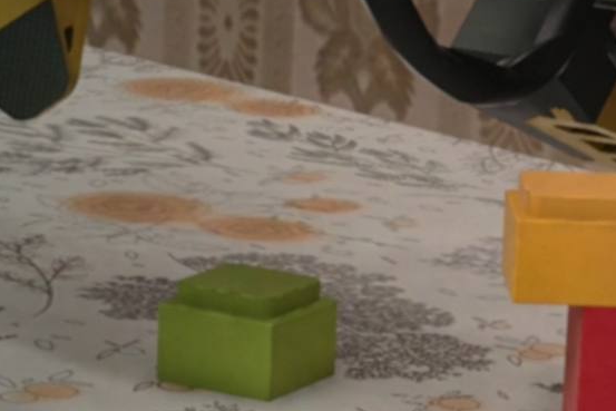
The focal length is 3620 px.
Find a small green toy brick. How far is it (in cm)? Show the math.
Pixel: (236, 316)
Opposite edges: (158, 315), (335, 347)
Span in the image = sqrt((335 - 158)**2 + (347 - 315)**2) = 180 px
True span ~ 4.4 cm
Depth = focal length * true span / span in the image = 3620 * 4.4 / 180 = 88.5 cm
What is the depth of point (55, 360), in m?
0.880
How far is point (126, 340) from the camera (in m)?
0.902
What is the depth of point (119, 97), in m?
1.197
